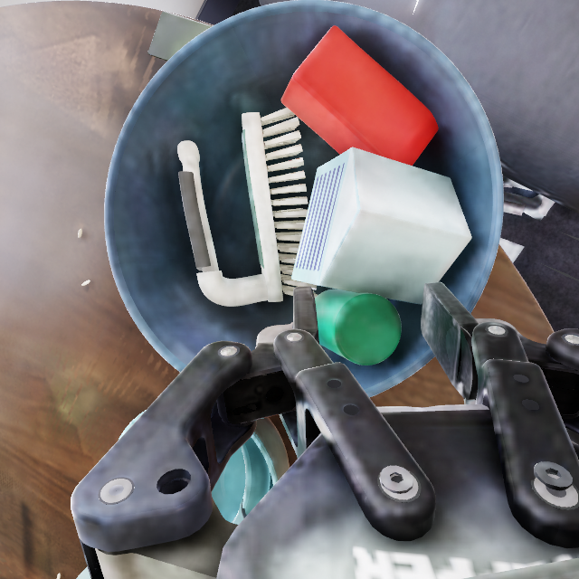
- Range to the white brush seen at 265,234? Answer in a sentence.
- The estimated depth of the white brush seen at 265,234 from the camera is 224 mm.
- Checking: how far is the white box seen at 416,218 from my camera right now? Answer in a sentence.
- The distance between the lens and the white box seen at 416,218 is 164 mm.
- Need the closer of the spot at 205,290 and the spot at 568,16 to the camera. Answer in a sentence.
- Of the spot at 205,290 and the spot at 568,16, the lower depth value goes to the spot at 205,290.
- Quick one: depth of the spot at 565,377? Answer in a sentence.
- The range from the camera to the spot at 565,377 is 115 mm.
- Using depth, how far is the white brush seen at 265,234 from the spot at 62,11? Answer in a sentence.
- The distance from the white brush seen at 265,234 to the spot at 62,11 is 216 mm.
- Which of these is closer to the viewer: the spot at 262,241 or the spot at 80,173? Answer in a sentence.
- Looking at the spot at 262,241 and the spot at 80,173, what sits nearer the lens is the spot at 262,241.
- What distance separates the spot at 223,507 from the white box seen at 416,218? Answer in a sentence.
- The 3D distance between the spot at 223,507 and the white box seen at 416,218 comes to 195 mm.
